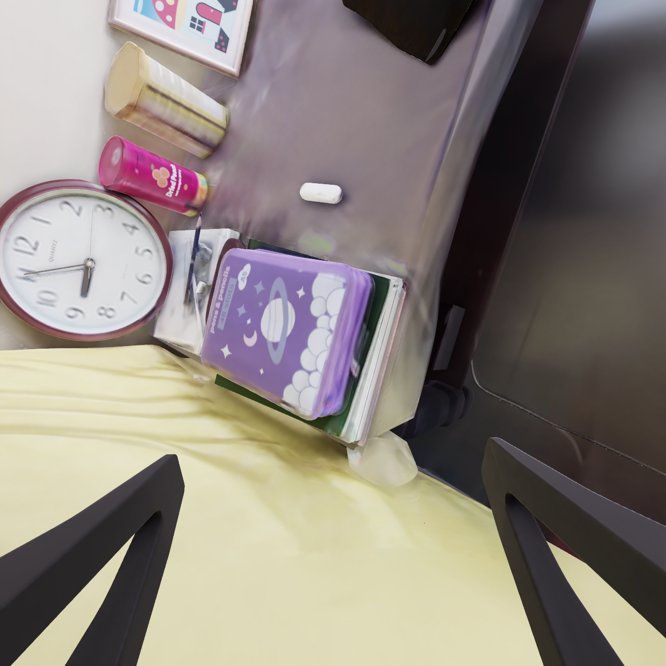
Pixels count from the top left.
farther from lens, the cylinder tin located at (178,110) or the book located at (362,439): cylinder tin
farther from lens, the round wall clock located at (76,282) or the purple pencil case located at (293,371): round wall clock
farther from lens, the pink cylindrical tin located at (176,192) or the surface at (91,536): pink cylindrical tin located at (176,192)
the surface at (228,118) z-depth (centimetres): 68.1
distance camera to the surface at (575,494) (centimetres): 7.5
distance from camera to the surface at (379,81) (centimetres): 50.1
